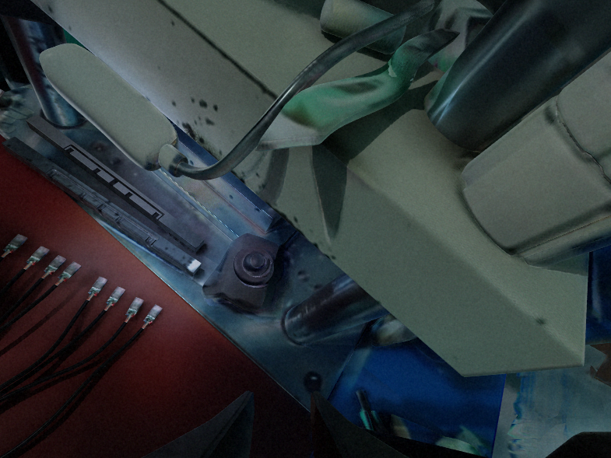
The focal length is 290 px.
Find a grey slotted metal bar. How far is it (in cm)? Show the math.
Pixel: (44, 164)
Opposite edges: (5, 140), (197, 271)
Size in pixels = sqrt((197 - 5)**2 + (271 - 140)**2) = 232 px
Physical size ~ 22.1 cm
Distance = focal length * physical size / size in pixels = 290 * 22.1 / 232 = 27.6 cm
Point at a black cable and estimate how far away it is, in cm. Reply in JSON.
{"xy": [75, 266], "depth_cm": 25.8}
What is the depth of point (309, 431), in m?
0.275
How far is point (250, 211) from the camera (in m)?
0.329
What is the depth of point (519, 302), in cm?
10.1
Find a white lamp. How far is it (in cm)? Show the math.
Pixel: (84, 91)
Opposite edges: (97, 128), (134, 88)
Size in pixels = sqrt((134 - 97)**2 + (128 - 88)**2) = 54 px
Physical size ~ 2.7 cm
Distance = focal length * physical size / size in pixels = 290 * 2.7 / 54 = 14.5 cm
